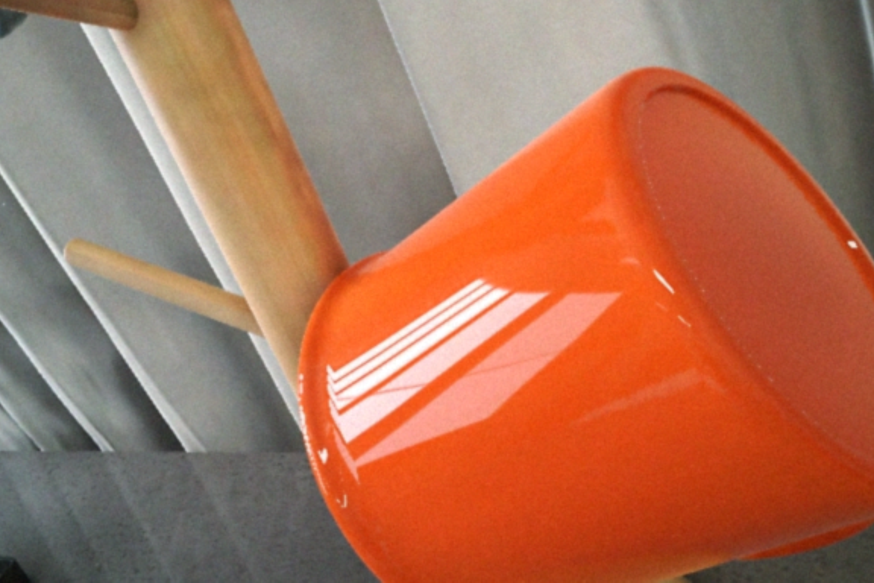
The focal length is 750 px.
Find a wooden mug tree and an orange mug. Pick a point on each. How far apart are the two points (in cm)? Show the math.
Wooden mug tree: pixel (246, 131), depth ~ 13.0 cm
Orange mug: pixel (574, 305), depth ~ 8.5 cm
Difference in the image plane ~ 5.2 cm
Depth difference = 13.0 - 8.5 = 4.5 cm
Distance = sqrt(difference in the image plane**2 + depth difference**2) = sqrt(5.2**2 + 4.5**2) = 6.9 cm
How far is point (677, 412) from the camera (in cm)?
7.9
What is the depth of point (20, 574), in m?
0.365
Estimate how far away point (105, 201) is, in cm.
37.6
